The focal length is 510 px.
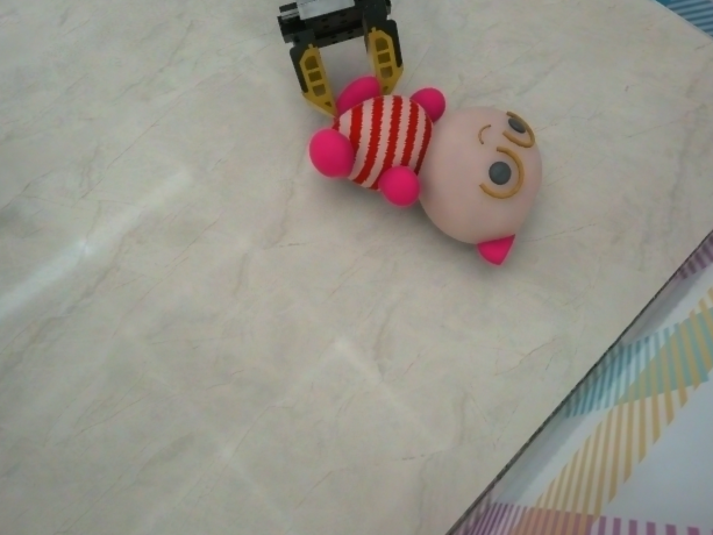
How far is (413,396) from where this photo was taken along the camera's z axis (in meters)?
0.413

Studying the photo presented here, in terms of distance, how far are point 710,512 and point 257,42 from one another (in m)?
0.551

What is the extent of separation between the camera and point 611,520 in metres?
0.223

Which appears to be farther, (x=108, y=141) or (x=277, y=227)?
(x=108, y=141)

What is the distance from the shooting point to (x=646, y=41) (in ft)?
1.883

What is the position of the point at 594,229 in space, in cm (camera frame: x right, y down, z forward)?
(22.2, -3.5, 47.8)

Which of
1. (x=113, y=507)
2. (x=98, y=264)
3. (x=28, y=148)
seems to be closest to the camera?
(x=113, y=507)

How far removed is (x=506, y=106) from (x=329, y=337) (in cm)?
30.5

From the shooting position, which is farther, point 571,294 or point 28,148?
point 28,148

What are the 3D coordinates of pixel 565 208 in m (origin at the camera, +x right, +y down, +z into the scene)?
(0.198, -0.056, 0.486)

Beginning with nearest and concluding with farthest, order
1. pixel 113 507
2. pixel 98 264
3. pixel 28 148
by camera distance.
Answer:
1. pixel 113 507
2. pixel 98 264
3. pixel 28 148

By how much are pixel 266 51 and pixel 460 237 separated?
0.993 feet

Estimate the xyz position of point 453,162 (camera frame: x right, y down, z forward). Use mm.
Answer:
(76, -83, 405)

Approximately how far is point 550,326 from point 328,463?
0.217m

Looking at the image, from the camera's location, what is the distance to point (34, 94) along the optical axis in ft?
1.703

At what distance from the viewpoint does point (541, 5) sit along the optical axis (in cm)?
59.1

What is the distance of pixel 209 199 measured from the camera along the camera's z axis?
18.82 inches

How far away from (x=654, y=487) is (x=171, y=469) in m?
0.320

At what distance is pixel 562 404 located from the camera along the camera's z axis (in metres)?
0.427

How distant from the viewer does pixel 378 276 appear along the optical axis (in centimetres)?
45.3

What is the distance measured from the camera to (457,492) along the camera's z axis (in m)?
0.386

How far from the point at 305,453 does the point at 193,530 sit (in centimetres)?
9.4

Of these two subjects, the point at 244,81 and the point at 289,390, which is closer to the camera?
the point at 289,390
